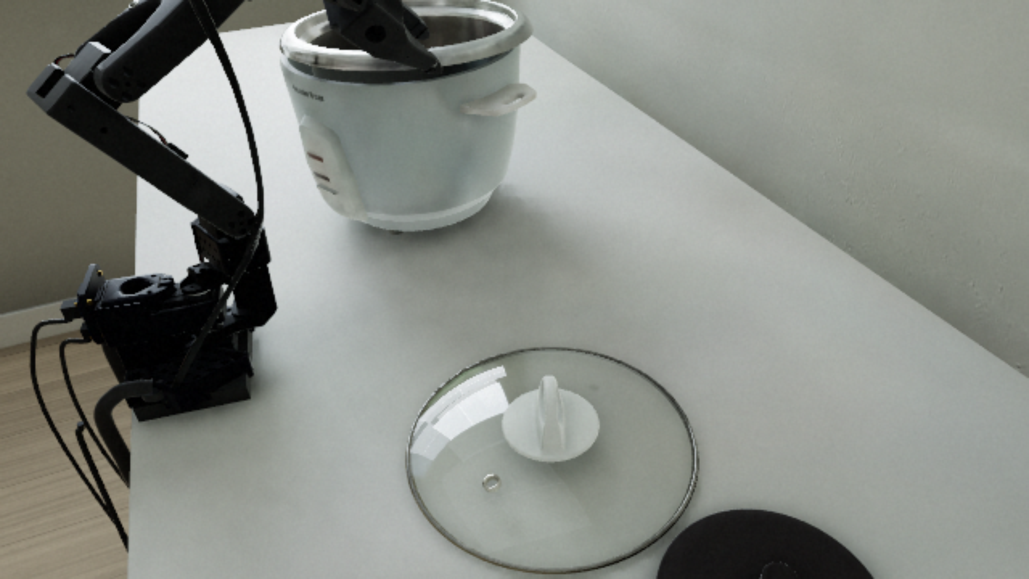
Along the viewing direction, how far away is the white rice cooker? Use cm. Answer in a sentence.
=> The image puts the white rice cooker at a depth of 61.1 centimeters.
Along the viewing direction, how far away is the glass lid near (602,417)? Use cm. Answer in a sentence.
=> The image puts the glass lid near (602,417) at a depth of 48.9 centimeters.
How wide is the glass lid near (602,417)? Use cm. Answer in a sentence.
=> For the glass lid near (602,417), the width is 19.3 centimeters.
